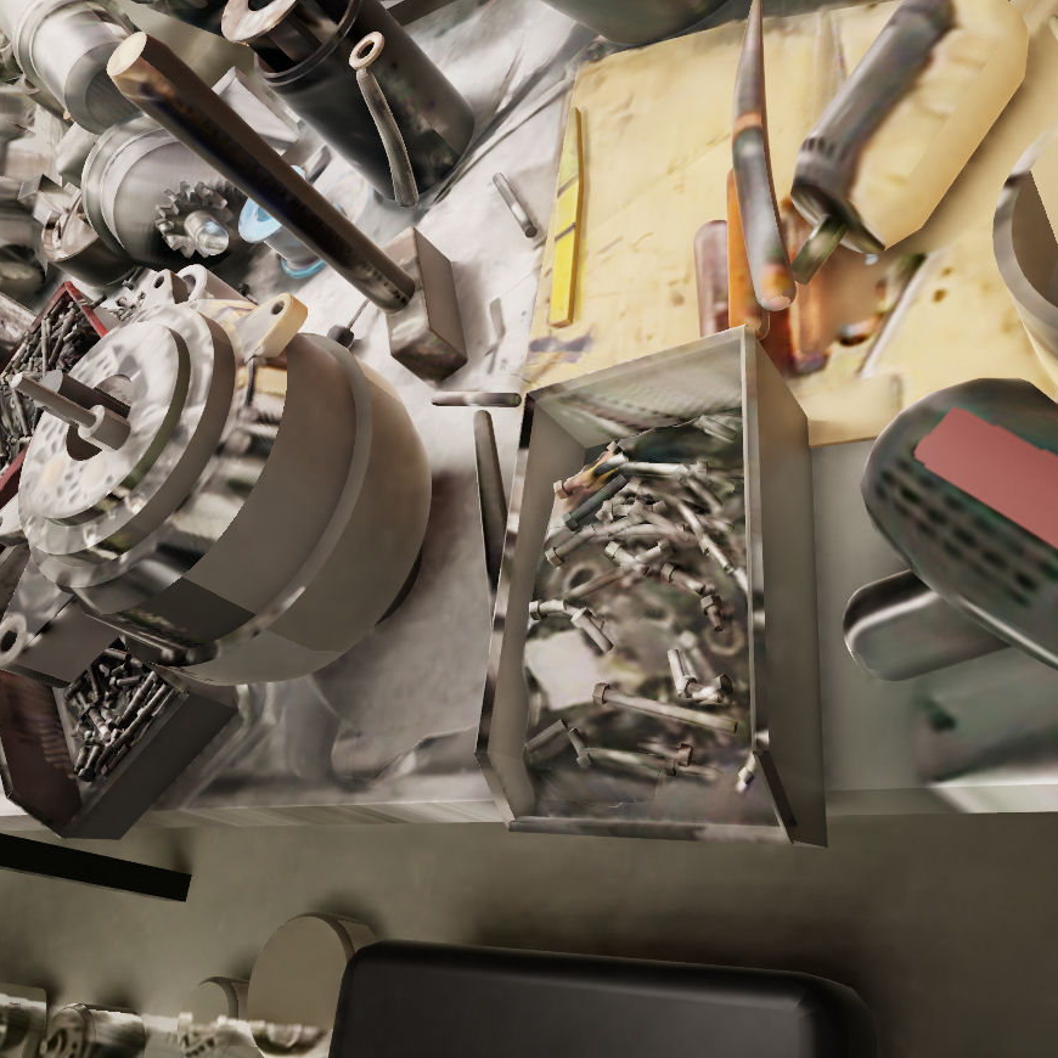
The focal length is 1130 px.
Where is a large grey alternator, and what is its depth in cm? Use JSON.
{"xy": [247, 542], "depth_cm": 41.8}
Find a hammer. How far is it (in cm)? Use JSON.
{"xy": [418, 275], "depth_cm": 58.2}
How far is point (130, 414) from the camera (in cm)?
42.6
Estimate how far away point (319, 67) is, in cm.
59.4
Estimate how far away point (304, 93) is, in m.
0.607
